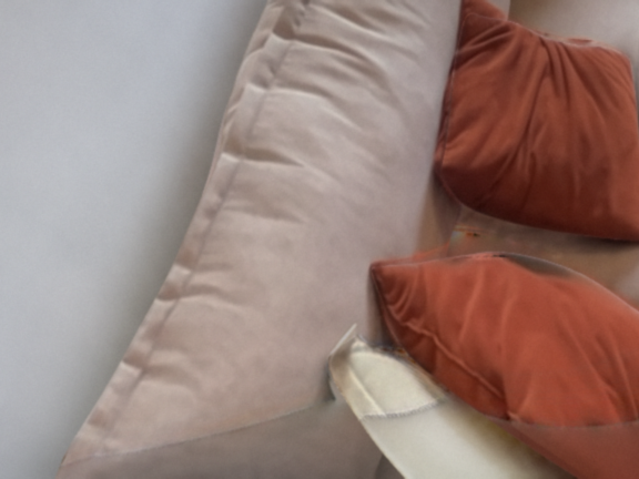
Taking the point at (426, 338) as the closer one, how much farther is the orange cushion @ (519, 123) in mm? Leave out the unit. 231
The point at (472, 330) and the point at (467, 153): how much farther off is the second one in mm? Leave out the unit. 199
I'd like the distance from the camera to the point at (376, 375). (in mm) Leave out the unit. 1007
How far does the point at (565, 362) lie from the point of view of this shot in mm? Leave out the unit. 954
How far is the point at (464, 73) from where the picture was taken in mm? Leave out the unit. 1275
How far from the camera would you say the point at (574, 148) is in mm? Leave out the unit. 1263
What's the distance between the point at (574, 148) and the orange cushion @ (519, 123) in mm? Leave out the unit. 94
